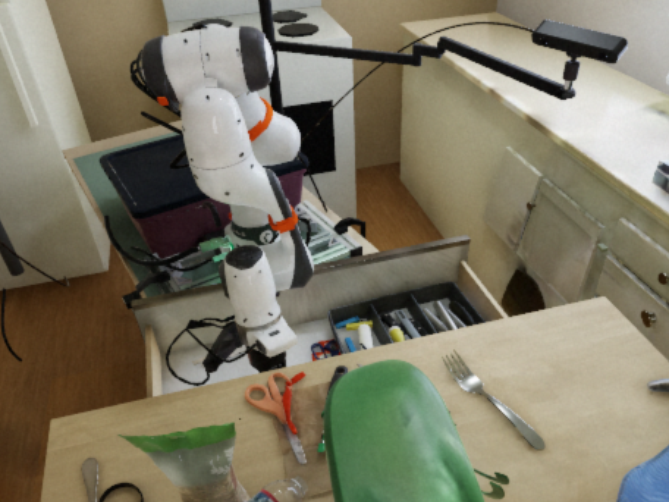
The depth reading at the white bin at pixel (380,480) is 0.6 m.
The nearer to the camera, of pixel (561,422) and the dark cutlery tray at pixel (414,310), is pixel (561,422).
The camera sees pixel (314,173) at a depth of 2.8 m.
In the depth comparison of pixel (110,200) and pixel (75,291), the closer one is pixel (110,200).
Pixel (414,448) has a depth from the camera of 0.6 m.
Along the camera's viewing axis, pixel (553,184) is 1.9 m out.
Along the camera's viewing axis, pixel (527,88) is 2.1 m out.
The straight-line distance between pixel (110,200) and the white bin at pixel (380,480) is 1.6 m.
